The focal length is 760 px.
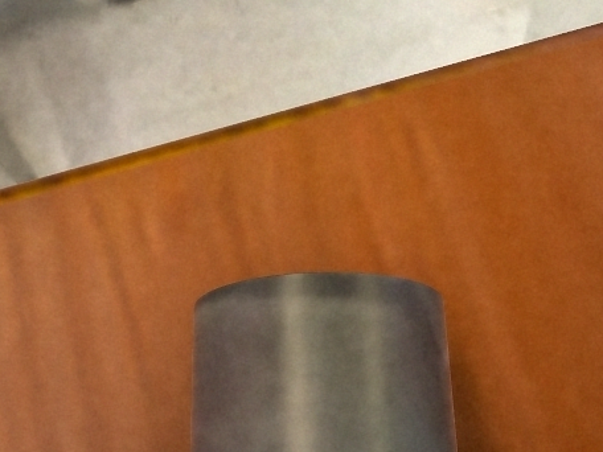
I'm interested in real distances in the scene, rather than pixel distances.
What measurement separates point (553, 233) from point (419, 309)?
71 mm

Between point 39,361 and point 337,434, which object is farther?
point 39,361

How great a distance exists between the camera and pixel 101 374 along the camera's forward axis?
0.542 ft

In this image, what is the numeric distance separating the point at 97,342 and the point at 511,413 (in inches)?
3.55

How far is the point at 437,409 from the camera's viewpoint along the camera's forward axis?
0.382 ft

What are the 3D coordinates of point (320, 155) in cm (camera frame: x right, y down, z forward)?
(0.5, -1.7, 18.4)

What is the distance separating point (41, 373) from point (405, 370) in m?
0.089

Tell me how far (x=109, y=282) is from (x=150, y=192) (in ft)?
0.077

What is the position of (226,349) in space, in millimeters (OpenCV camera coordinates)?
(-11, 19, 117)

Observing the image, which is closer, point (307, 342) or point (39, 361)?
point (307, 342)

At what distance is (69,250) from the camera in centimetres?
17.5

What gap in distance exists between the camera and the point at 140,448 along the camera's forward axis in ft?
0.524

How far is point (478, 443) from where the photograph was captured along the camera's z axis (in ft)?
0.526

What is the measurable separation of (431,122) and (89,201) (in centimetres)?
8.5

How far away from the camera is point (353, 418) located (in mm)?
108

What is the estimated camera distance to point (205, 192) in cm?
18.1

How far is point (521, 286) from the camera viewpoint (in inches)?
6.79

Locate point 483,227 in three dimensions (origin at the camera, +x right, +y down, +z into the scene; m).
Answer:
(0.042, 0.000, 0.178)

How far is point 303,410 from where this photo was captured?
0.108 m
